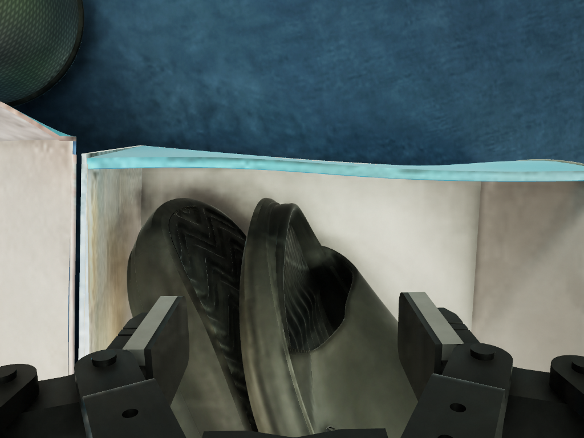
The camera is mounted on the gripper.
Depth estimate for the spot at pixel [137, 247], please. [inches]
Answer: about 7.9 inches
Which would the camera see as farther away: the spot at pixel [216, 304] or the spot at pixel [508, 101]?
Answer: the spot at pixel [508, 101]
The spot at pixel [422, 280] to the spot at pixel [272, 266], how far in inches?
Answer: about 4.9 inches
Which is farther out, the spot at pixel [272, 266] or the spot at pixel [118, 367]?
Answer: the spot at pixel [272, 266]
